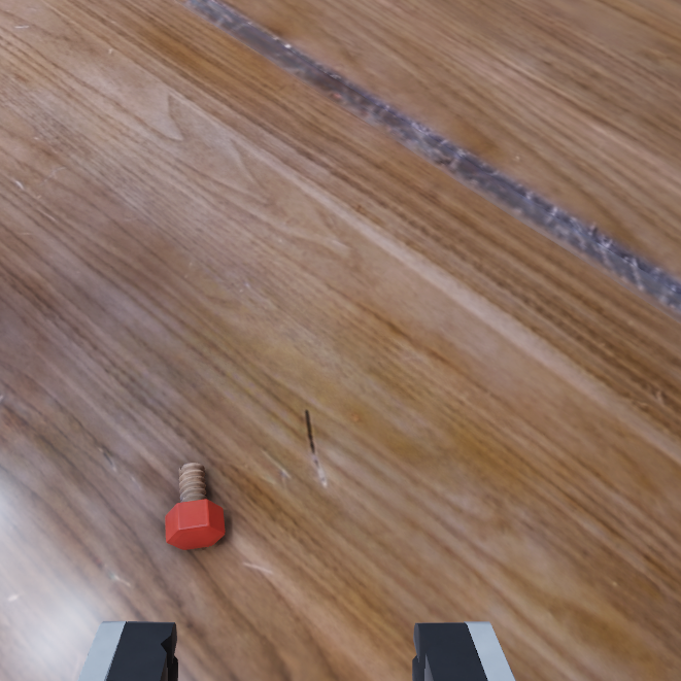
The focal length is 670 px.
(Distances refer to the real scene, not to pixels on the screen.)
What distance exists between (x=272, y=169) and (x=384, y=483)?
19.8cm

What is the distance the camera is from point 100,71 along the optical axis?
422 mm

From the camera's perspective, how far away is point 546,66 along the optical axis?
470mm

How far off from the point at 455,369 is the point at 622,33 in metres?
0.31

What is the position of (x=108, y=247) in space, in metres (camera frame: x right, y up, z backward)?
(-0.132, 0.053, -0.370)

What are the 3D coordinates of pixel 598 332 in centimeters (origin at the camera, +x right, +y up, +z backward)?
(14.1, 0.6, -38.6)

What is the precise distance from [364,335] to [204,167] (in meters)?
0.14

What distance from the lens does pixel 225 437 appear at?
13.22 inches

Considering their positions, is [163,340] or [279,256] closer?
[163,340]

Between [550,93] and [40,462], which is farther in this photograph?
[550,93]

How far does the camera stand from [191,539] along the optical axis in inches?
11.86

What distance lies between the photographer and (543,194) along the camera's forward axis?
422 millimetres

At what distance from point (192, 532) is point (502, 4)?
0.43 m

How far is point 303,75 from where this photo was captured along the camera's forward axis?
1.446 feet

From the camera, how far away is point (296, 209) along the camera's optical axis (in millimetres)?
396

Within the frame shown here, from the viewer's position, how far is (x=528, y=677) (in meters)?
0.31

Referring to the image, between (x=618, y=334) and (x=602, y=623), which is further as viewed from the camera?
(x=618, y=334)

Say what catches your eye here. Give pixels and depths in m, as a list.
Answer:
- red hexagonal block (189, 518): 0.295 m
